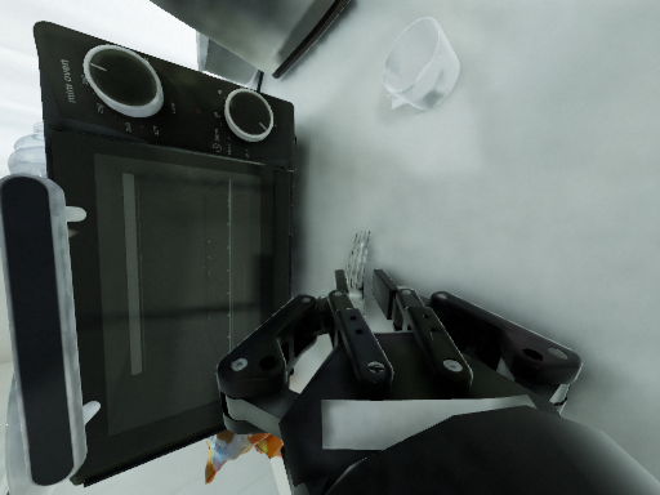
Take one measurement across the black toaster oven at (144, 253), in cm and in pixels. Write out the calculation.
Actual size ≈ 36.0 cm
Endpoints: (136, 466), (152, 55)
Apparent size = √((152 − 136)² + (466 − 55)²) = 411 px
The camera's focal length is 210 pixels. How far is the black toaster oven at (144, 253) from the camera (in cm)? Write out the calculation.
Distance from the camera = focal length × actual size / apparent size = 210 × 36.0 / 411 = 18.4 cm
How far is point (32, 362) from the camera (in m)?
0.133
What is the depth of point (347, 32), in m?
0.193
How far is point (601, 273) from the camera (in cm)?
8.4
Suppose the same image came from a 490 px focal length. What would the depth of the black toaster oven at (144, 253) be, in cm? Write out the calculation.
Distance from the camera = focal length × actual size / apparent size = 490 × 36.0 / 411 = 42.9 cm
